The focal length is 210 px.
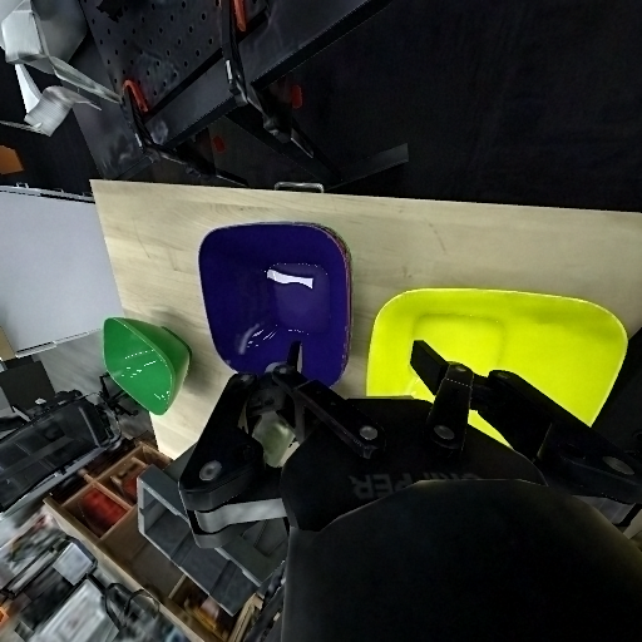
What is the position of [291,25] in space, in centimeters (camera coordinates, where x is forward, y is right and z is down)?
(25.5, -3.6, -35.7)

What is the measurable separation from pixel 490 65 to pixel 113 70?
45.78 inches

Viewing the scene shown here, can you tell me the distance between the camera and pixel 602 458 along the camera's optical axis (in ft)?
0.220

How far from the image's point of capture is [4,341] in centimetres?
104.4

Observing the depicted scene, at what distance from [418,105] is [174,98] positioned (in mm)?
979

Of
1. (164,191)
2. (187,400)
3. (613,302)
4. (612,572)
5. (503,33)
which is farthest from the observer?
(503,33)

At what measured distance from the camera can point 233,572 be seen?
512mm

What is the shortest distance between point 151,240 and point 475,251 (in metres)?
0.557

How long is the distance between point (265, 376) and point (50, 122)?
587 mm

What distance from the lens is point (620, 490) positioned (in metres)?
0.062

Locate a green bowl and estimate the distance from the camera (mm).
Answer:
[139,355], 524 mm

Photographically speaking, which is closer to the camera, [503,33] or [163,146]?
[163,146]

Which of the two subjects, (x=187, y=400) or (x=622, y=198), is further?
(x=622, y=198)

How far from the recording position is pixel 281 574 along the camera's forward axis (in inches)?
17.85

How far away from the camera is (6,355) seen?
1.060m

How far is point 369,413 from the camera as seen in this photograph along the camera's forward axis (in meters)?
0.087

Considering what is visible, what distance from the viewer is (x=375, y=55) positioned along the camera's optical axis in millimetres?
864

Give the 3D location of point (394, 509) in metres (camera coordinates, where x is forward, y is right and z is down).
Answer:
(0.036, 0.013, 0.033)
